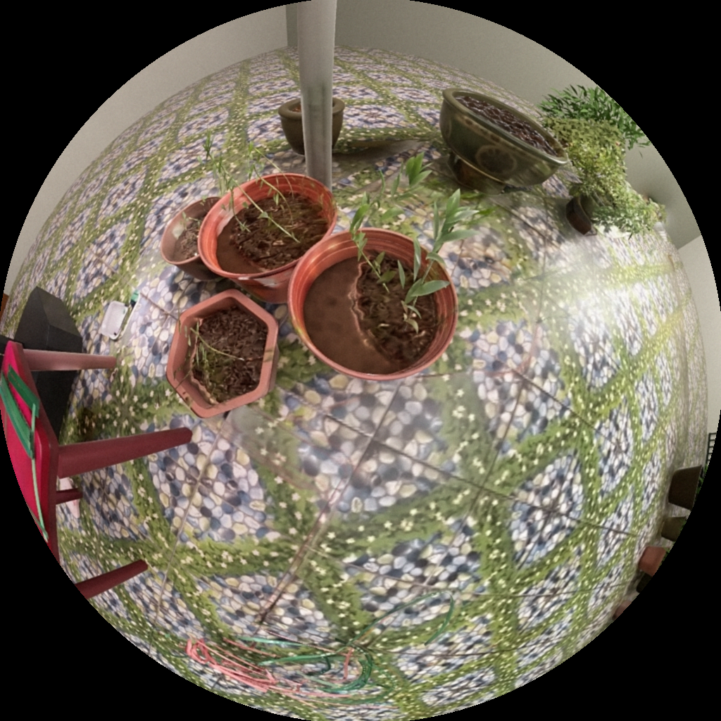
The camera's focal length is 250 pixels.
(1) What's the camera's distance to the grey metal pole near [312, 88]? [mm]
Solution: About 361mm.
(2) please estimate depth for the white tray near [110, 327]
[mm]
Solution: About 660mm.
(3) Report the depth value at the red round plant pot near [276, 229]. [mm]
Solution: About 572mm.
